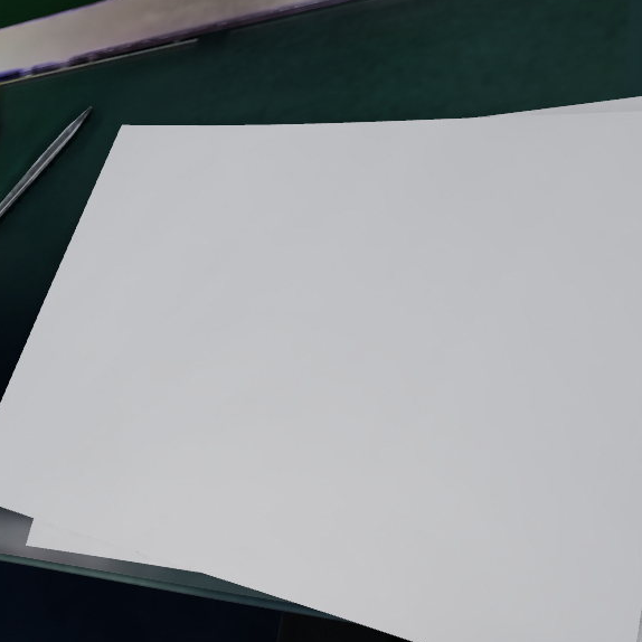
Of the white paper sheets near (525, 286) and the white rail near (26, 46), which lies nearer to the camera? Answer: the white paper sheets
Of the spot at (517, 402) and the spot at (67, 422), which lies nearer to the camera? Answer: the spot at (517, 402)
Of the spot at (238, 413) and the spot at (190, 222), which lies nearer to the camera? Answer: the spot at (238, 413)
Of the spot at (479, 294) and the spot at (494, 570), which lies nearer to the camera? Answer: the spot at (494, 570)
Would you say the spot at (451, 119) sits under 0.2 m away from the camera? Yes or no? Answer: no
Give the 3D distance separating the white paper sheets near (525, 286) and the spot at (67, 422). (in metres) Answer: 0.210 m
